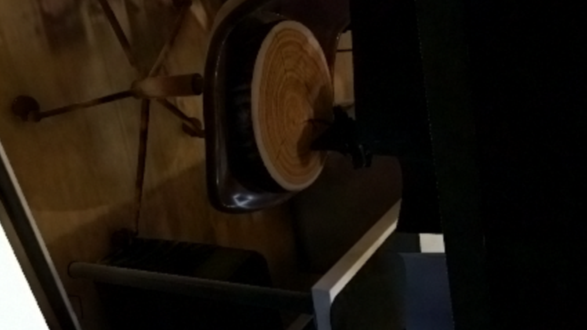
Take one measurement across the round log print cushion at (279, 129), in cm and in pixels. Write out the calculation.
Physical span: about 35.1 cm
Edge pixels: (279, 19), (279, 192)
Apparent span = 192 - 19 = 173 px
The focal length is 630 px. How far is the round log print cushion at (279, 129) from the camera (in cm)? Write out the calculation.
Depth = focal length * physical span / apparent span = 630 * 35.1 / 173 = 127.8 cm
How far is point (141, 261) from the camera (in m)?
1.577
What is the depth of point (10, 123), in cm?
141.8
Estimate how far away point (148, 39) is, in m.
1.758
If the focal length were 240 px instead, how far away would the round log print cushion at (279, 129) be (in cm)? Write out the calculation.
Depth = focal length * physical span / apparent span = 240 * 35.1 / 173 = 48.7 cm
